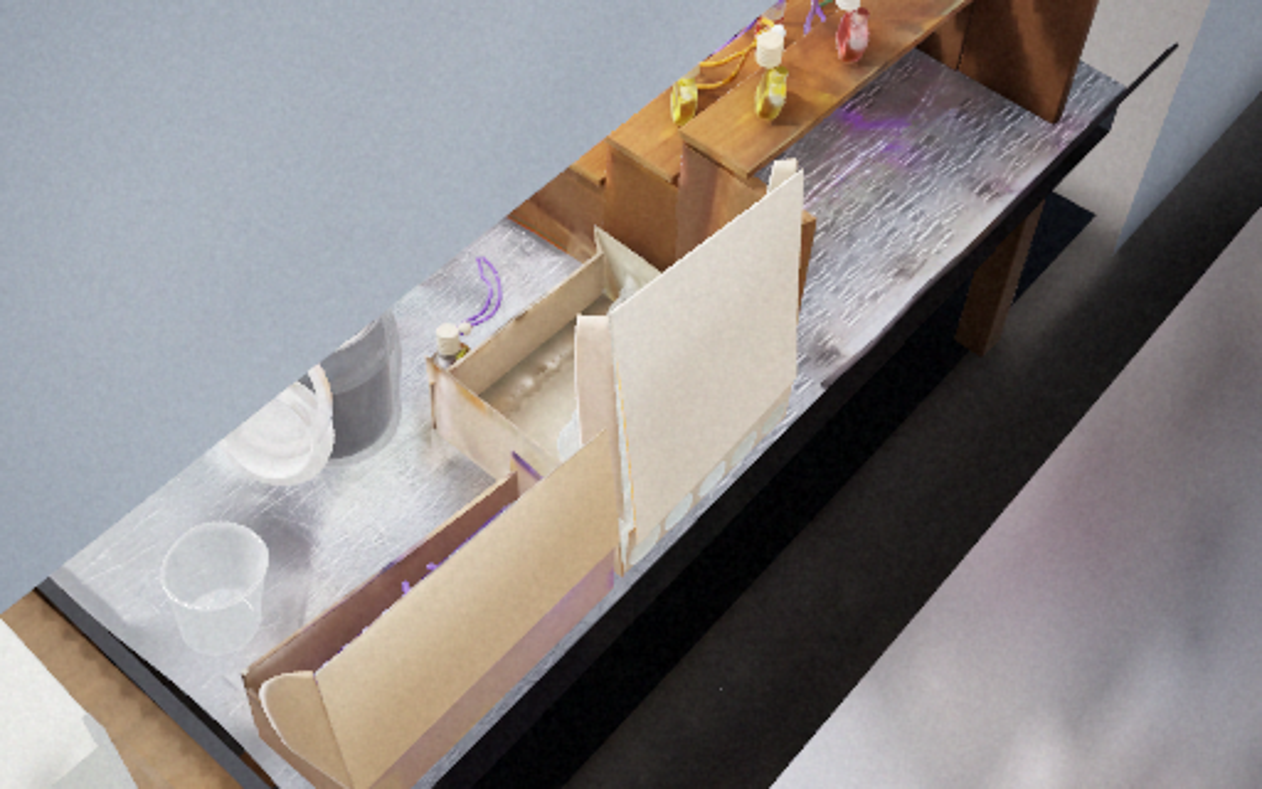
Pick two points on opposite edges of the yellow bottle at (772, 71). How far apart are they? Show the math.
True size: about 6.7 cm
Edges: (772, 27), (772, 117)
Size in pixels = 117 - 27 = 90 px
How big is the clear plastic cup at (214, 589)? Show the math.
True size: about 9.6 cm
Edges: (214, 522), (214, 655)
Size in pixels = 655 - 522 = 133 px
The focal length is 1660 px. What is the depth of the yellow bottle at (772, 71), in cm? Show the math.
Depth = focal length * true size / size in pixels = 1660 * 6.7 / 90 = 123.6 cm
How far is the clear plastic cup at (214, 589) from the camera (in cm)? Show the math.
Depth = focal length * true size / size in pixels = 1660 * 9.6 / 133 = 119.8 cm
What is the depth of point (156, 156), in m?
0.589
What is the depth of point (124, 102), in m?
0.563
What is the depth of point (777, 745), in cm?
160.4
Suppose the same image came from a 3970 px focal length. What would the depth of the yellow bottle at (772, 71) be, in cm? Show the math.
Depth = focal length * true size / size in pixels = 3970 * 6.7 / 90 = 295.5 cm
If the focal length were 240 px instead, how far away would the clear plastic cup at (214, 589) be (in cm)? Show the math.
Depth = focal length * true size / size in pixels = 240 * 9.6 / 133 = 17.3 cm
